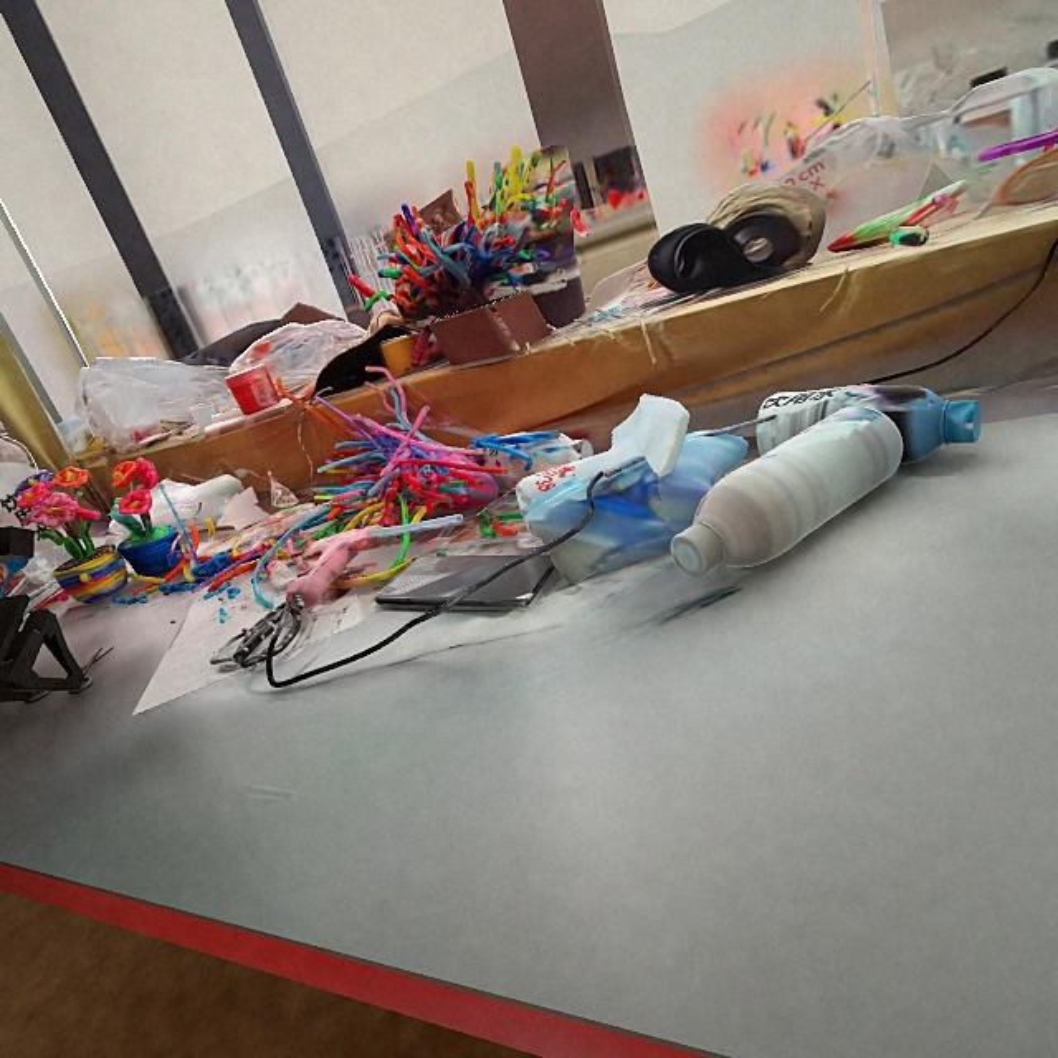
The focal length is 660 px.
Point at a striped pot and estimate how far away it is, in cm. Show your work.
Location: (106, 572)
Opposite edges: (44, 469), (98, 601)
Span in pixels = sqrt((98 - 44)^2 + (601 - 469)^2) = 143 px
True span: about 18.1 cm
Depth = focal length * true span / span in pixels = 660 * 18.1 / 143 = 83.5 cm
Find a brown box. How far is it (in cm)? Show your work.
Location: (509, 324)
Opposite edges: (439, 344), (541, 314)
Span in pixels = sqrt((541 - 439)^2 + (344 - 314)^2) = 106 px
True span: about 13.2 cm
Depth = focal length * true span / span in pixels = 660 * 13.2 / 106 = 82.2 cm
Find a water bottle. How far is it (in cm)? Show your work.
Location: (772, 501)
Opposite edges: (762, 454), (809, 533)
Span in pixels = sqrt((809 - 762)^2 + (533 - 454)^2) = 92 px
True span: about 6.0 cm
Depth = focal length * true span / span in pixels = 660 * 6.0 / 92 = 43.0 cm
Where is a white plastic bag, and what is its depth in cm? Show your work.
Location: (139, 400)
Opposite edges: (152, 357), (152, 439)
Span in pixels = 439 - 357 = 82 px
True span: about 15.8 cm
Depth = focal length * true span / span in pixels = 660 * 15.8 / 82 = 127.2 cm
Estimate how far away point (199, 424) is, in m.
1.105
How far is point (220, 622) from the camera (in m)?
0.623
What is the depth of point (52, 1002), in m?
1.223
